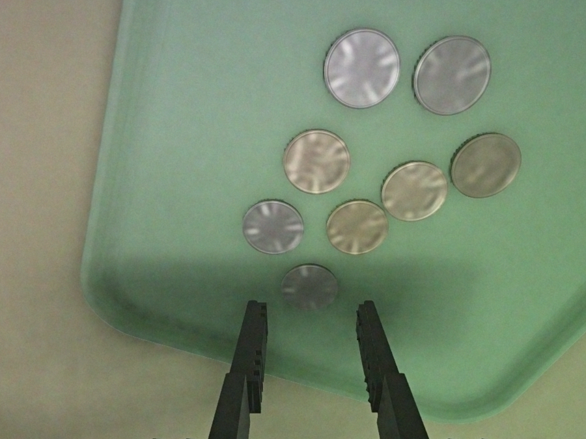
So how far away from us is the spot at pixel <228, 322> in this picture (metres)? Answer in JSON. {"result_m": 0.171}
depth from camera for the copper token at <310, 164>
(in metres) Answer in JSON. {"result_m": 0.133}
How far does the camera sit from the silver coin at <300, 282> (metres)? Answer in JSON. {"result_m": 0.157}
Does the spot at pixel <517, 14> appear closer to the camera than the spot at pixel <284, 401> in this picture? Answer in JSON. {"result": true}
